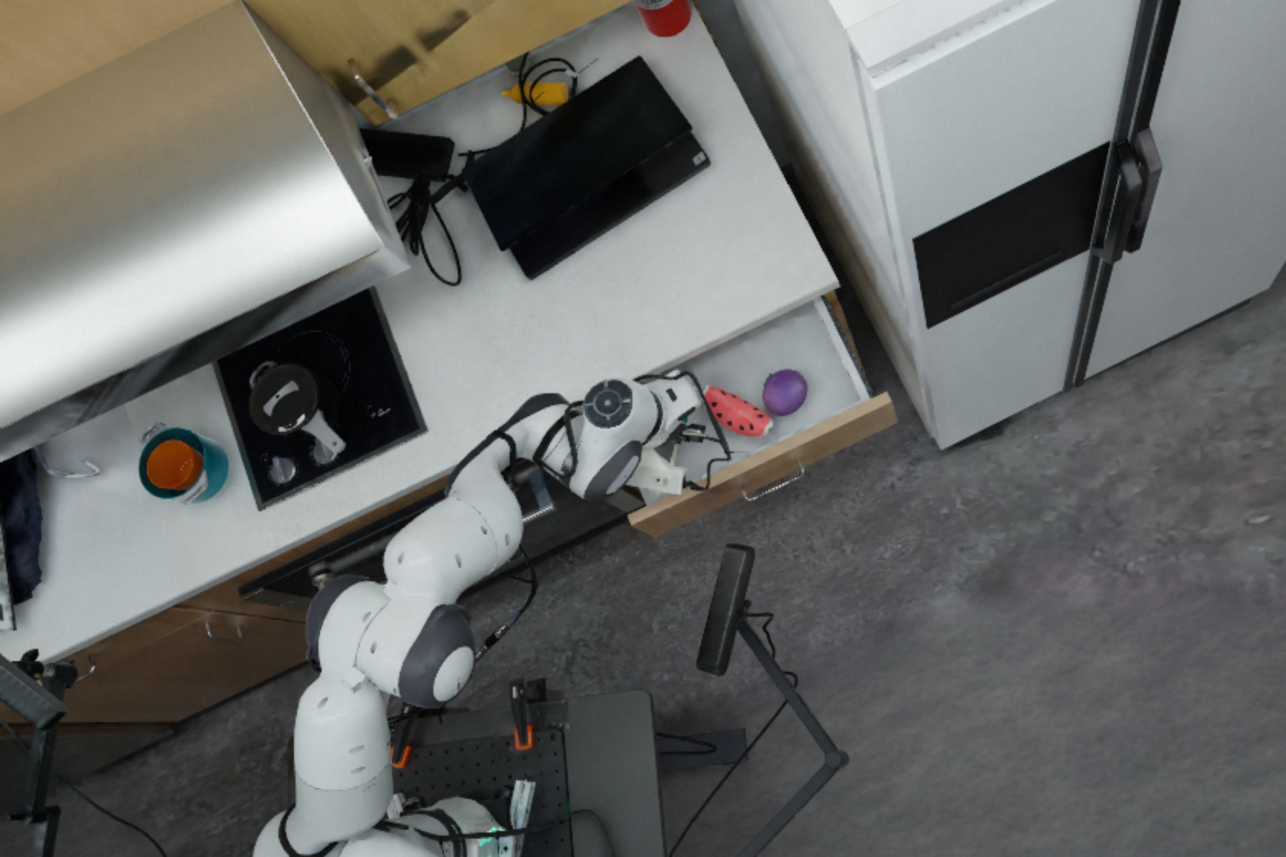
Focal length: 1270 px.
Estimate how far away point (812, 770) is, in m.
2.653
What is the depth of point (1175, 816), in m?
2.529
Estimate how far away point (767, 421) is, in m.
2.065
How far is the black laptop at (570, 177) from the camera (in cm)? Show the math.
Real span ≈ 35.4 cm
Edge pixels: (489, 229), (678, 108)
Span in pixels = √((678 − 489)² + (229 − 108)²) = 224 px
Depth = focal length × real span / span in pixels = 1270 × 35.4 / 224 = 200.7 cm
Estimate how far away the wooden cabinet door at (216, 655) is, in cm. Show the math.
Real span ≈ 46.2 cm
Edge pixels: (78, 722), (292, 620)
Span in pixels = √((292 − 78)² + (722 − 620)²) = 237 px
Depth = focal length × real span / span in pixels = 1270 × 46.2 / 237 = 247.6 cm
